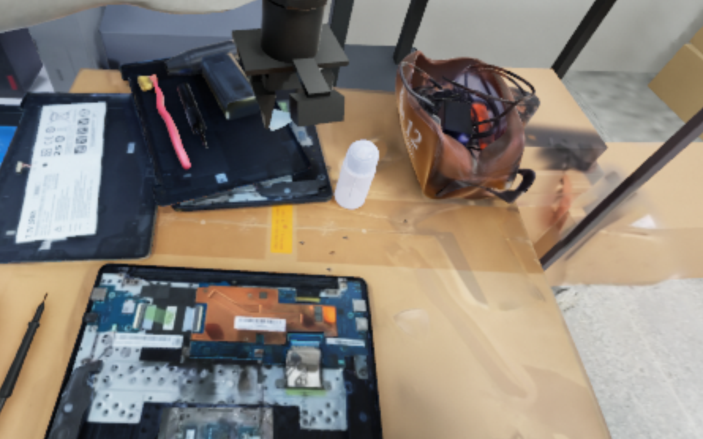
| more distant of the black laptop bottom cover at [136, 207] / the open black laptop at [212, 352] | The black laptop bottom cover |
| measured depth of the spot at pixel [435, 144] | 53.5 centimetres |
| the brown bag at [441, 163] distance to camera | 54.4 centimetres |
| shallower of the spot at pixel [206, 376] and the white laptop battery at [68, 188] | The spot at pixel [206, 376] |
